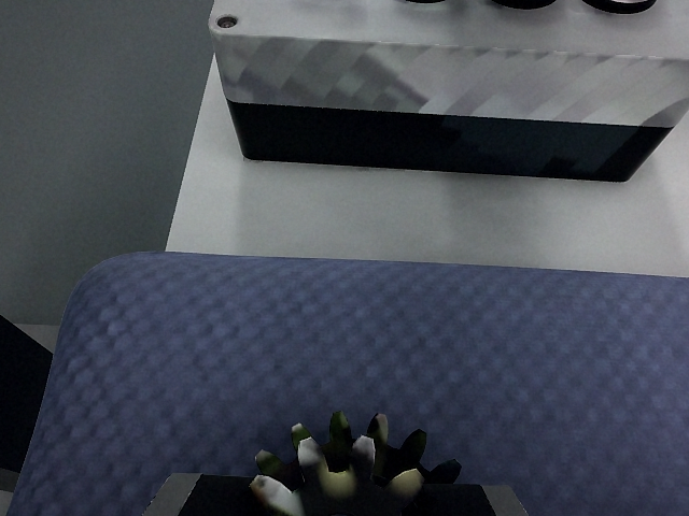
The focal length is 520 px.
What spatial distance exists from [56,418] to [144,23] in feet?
5.252

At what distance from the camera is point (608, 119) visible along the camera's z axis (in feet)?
0.625

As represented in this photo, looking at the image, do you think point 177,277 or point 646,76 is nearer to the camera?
point 177,277

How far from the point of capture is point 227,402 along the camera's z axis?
130 mm

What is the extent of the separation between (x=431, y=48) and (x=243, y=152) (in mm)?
91

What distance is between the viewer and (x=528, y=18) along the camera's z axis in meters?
0.176

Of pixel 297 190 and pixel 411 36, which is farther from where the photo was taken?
pixel 297 190

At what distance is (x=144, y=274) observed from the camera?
150 mm

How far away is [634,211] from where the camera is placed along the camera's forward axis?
0.709 feet

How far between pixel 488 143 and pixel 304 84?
0.247ft

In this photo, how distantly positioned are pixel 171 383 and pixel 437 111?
13.0 cm

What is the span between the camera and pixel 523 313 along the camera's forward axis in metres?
0.144

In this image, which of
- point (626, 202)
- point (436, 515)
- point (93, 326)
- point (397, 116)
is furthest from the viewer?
point (626, 202)

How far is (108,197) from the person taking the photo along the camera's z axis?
117.2 cm

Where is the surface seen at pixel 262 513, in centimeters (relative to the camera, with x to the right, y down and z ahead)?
(-1.5, 4.6, 9.5)

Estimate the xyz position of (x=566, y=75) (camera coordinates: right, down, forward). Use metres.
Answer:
(0.074, -0.061, 0.175)

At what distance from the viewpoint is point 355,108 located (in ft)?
0.635
